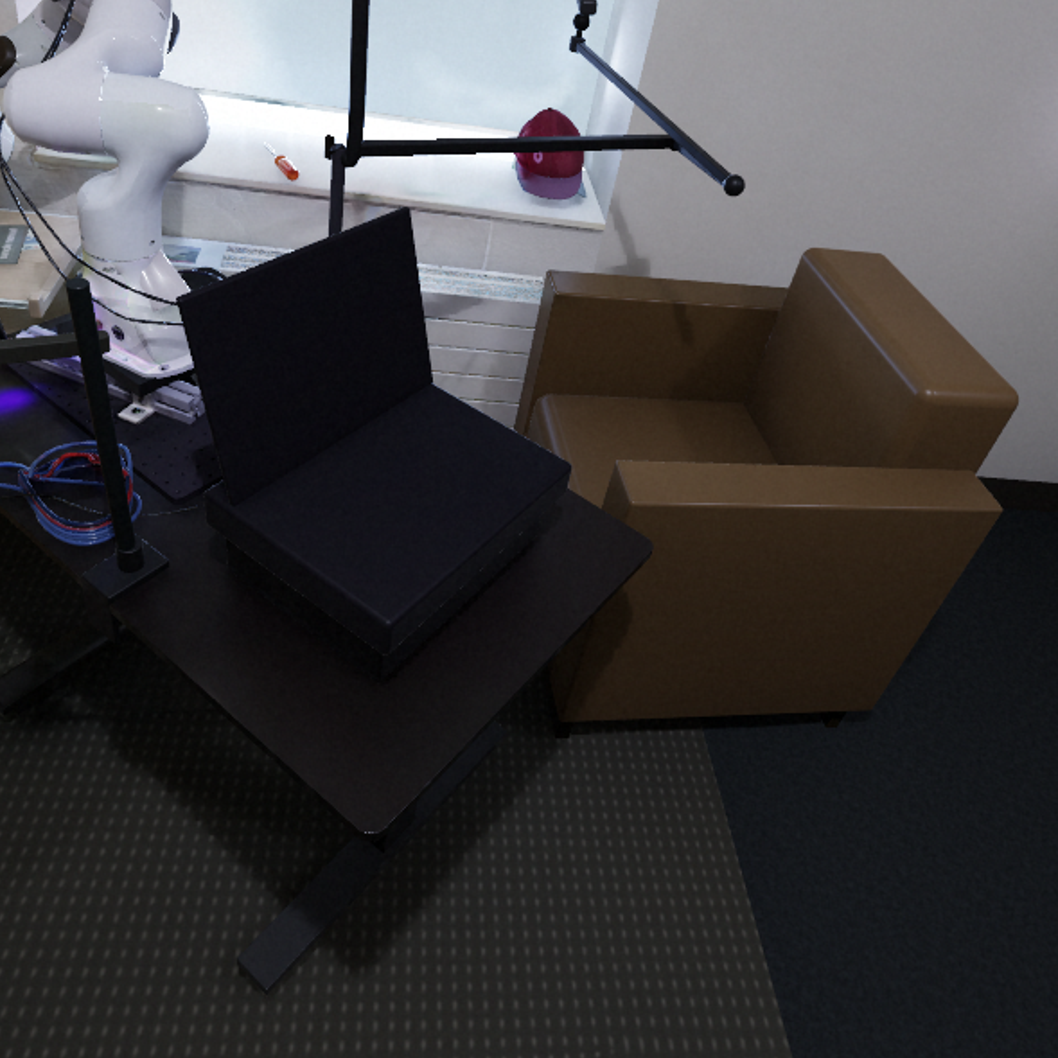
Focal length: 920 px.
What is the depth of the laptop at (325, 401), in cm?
110.9
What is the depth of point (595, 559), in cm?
130.4
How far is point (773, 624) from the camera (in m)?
1.728
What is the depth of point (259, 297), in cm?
104.2
